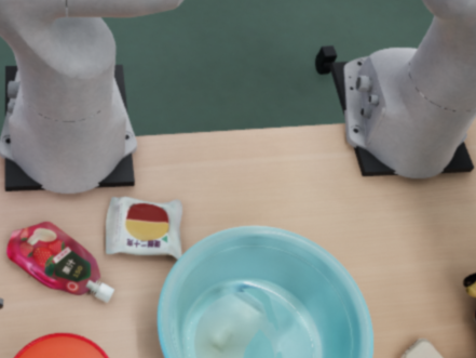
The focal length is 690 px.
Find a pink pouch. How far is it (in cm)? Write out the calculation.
Pixel: (81, 269)
Edges: (16, 230), (96, 291)
Span in pixels = sqrt((96 - 16)^2 + (291 - 230)^2) = 101 px
Physical span ≈ 12.3 cm
Distance = focal length * physical span / span in pixels = 690 * 12.3 / 101 = 84.0 cm
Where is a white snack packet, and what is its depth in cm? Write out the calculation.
Pixel: (147, 227)
Edges: (105, 226), (179, 229)
Span in pixels = sqrt((179 - 105)^2 + (229 - 226)^2) = 74 px
Physical span ≈ 9.5 cm
Distance = focal length * physical span / span in pixels = 690 * 9.5 / 74 = 88.6 cm
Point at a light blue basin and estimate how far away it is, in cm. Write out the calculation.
Pixel: (222, 323)
Edges: (157, 332), (372, 332)
Span in pixels = 372 - 157 = 215 px
Physical span ≈ 24.2 cm
Distance = focal length * physical span / span in pixels = 690 * 24.2 / 215 = 77.7 cm
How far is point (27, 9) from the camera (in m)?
0.640
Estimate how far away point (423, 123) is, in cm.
91.6
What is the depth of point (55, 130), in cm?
81.4
